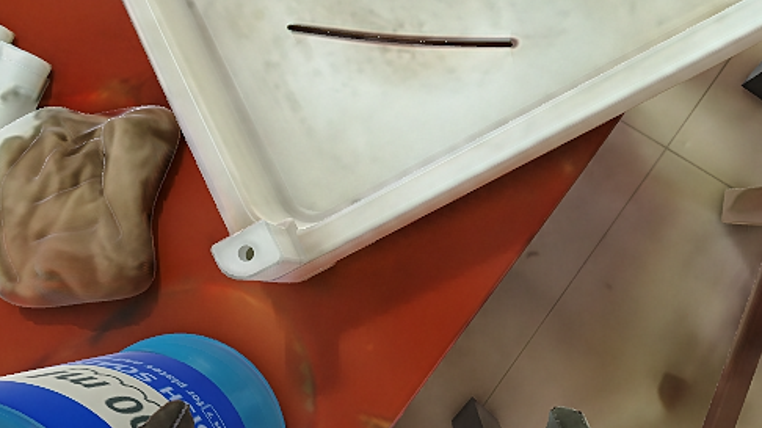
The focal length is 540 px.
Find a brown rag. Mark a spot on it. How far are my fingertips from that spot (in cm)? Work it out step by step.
Where the fingertips would meet: at (368, 427), depth: about 9.9 cm
Brown rag: at (68, 234), depth: about 28.4 cm
Ahead = object depth - fingertip depth = 28.4 - 9.9 = 18.5 cm
Right of the fingertips: about -15.8 cm
Down from the fingertips: about -3.2 cm
Total distance = sqrt(ahead^2 + right^2 + down^2) = sqrt(18.5^2 + (-15.8)^2 + (-3.2)^2) = 24.5 cm
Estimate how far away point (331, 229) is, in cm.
24.1
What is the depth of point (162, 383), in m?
0.213
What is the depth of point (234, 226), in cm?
24.8
